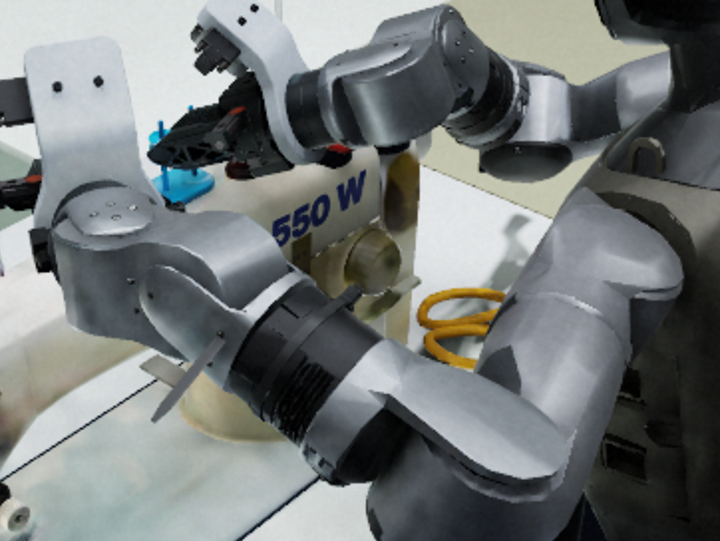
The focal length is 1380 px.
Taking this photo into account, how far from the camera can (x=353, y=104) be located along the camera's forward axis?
0.84 meters

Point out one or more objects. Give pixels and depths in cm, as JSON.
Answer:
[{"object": "orange handled scissors", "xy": [472, 329], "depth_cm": 118.8}]

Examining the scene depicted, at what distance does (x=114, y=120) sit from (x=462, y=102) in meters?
0.30

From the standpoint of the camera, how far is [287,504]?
3.344 ft

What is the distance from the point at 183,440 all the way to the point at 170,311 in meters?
0.52

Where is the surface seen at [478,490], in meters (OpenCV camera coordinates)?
(0.045, 0.084, 0.529)

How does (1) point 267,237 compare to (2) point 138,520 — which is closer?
(1) point 267,237

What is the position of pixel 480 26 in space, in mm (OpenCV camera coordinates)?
(146, -297, 1717)

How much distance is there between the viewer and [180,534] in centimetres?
99.1

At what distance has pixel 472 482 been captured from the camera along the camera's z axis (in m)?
0.53

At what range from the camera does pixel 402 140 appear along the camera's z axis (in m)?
0.83

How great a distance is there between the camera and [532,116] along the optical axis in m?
0.97

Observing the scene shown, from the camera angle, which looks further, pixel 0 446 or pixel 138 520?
pixel 138 520

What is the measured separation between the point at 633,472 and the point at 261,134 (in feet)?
1.01

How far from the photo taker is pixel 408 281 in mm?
1114

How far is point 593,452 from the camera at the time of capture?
59.4cm

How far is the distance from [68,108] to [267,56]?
21.5 centimetres

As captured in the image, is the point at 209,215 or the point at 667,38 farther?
the point at 667,38
